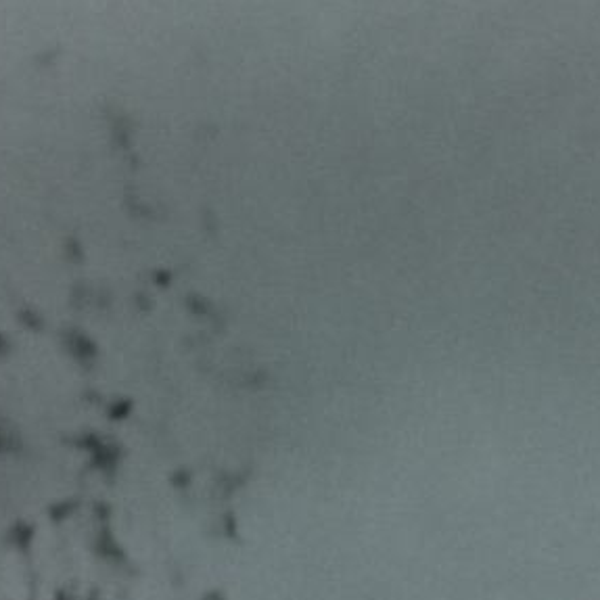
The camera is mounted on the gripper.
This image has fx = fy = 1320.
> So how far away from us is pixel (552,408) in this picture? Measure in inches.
Roughly 8.0 inches from the viewpoint.
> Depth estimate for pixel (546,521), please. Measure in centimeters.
Approximately 20.0 centimeters.
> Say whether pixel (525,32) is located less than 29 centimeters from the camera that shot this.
Yes
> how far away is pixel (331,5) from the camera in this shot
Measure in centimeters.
Close to 21.9 centimeters.
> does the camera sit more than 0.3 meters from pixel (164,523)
No
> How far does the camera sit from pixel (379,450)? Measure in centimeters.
Looks like 20.3 centimeters.
